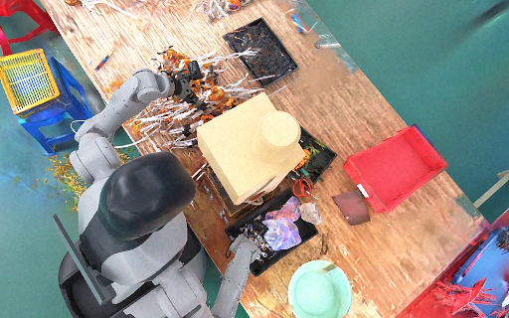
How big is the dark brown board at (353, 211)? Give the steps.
Actual span ≈ 16.0 cm
Edges: (345, 192), (358, 224)
Span in pixels = √((358 − 345)² + (224 − 192)²) = 35 px
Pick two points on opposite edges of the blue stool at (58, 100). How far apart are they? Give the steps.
Actual span ≈ 42.8 cm
Edges: (27, 132), (77, 82)
Span in pixels = √((77 − 27)² + (132 − 82)²) = 71 px
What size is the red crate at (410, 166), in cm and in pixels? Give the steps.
Actual span ≈ 42.4 cm
Edges: (360, 190), (429, 139)
Span in pixels = √((429 − 360)² + (190 − 139)²) = 86 px
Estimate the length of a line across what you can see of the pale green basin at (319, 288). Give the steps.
Actual span ≈ 27.2 cm
Edges: (288, 289), (350, 289)
Span in pixels = 350 − 288 = 62 px
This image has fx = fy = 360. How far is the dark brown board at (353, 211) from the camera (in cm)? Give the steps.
Depth = focal length × actual span / span in pixels = 360 × 16.0 / 35 = 164.6 cm
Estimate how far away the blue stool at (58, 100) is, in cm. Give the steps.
Depth = focal length × actual span / span in pixels = 360 × 42.8 / 71 = 217.0 cm
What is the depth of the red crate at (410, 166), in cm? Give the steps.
Depth = focal length × actual span / span in pixels = 360 × 42.4 / 86 = 177.5 cm
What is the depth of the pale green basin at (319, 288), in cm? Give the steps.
Depth = focal length × actual span / span in pixels = 360 × 27.2 / 62 = 157.9 cm
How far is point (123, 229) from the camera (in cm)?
76.6
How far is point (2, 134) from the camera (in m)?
2.332
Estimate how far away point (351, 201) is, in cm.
174.0
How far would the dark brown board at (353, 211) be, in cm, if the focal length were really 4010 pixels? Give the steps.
Depth = focal length × actual span / span in pixels = 4010 × 16.0 / 35 = 1833.1 cm
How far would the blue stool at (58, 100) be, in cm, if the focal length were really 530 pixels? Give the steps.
Depth = focal length × actual span / span in pixels = 530 × 42.8 / 71 = 319.5 cm
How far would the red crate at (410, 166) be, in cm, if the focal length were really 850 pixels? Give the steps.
Depth = focal length × actual span / span in pixels = 850 × 42.4 / 86 = 419.1 cm
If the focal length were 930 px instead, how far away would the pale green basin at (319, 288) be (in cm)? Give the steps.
Depth = focal length × actual span / span in pixels = 930 × 27.2 / 62 = 408.0 cm
